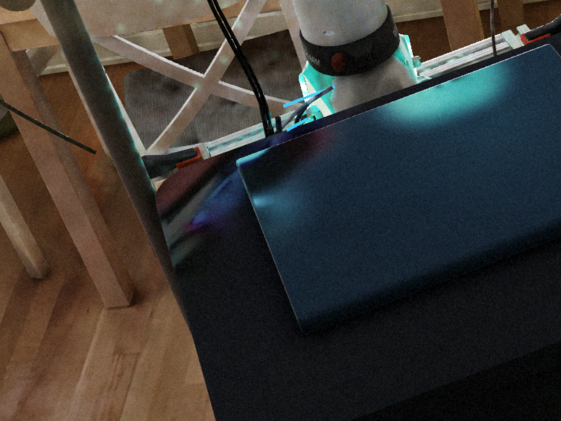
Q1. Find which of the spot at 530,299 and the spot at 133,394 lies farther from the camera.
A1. the spot at 133,394

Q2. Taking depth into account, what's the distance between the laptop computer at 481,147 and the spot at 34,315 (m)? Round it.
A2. approximately 1.7 m

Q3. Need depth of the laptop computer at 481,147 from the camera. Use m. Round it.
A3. approximately 1.3 m

